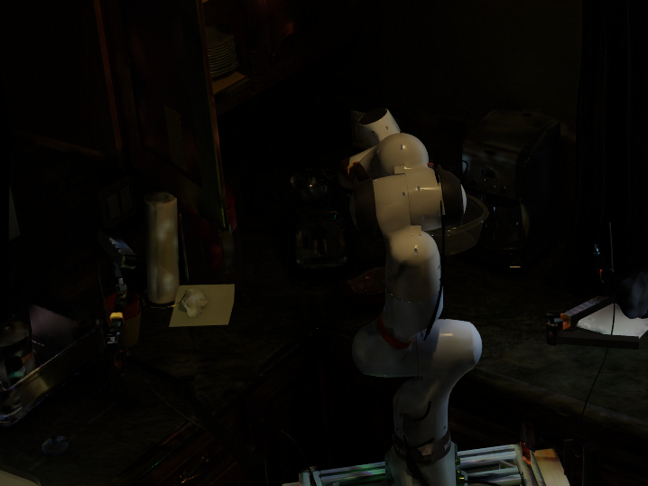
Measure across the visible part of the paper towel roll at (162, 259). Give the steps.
Real size: about 29.2 cm
Opposite edges: (159, 190), (164, 303)
Apparent size = sqrt((164 - 159)^2 + (303 - 190)^2) = 113 px
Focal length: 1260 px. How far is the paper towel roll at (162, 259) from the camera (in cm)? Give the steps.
Distance = focal length * real size / apparent size = 1260 * 29.2 / 113 = 325.6 cm
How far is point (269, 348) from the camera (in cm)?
301.0
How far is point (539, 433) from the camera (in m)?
2.850
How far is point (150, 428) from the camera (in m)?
2.758
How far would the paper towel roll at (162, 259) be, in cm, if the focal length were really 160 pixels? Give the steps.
Distance = focal length * real size / apparent size = 160 * 29.2 / 113 = 41.3 cm
